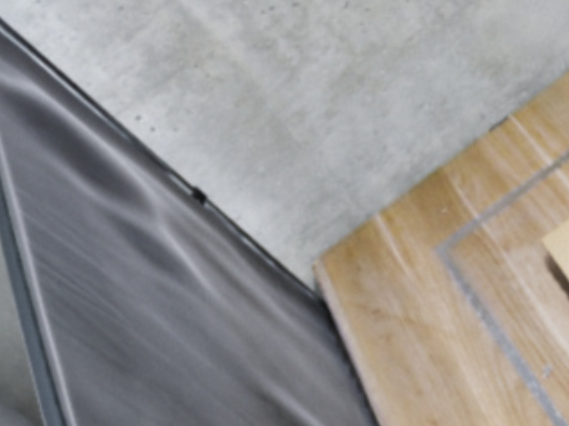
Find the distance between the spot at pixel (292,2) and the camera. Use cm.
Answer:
approx. 199 centimeters
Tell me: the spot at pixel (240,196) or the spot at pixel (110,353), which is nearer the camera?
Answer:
the spot at pixel (110,353)
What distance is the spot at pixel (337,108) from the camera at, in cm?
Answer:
approx. 211 centimeters
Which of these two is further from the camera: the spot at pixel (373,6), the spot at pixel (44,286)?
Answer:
the spot at pixel (373,6)
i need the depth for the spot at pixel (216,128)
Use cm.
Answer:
approx. 208 centimeters
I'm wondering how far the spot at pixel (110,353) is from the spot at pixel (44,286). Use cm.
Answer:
approx. 9 centimeters
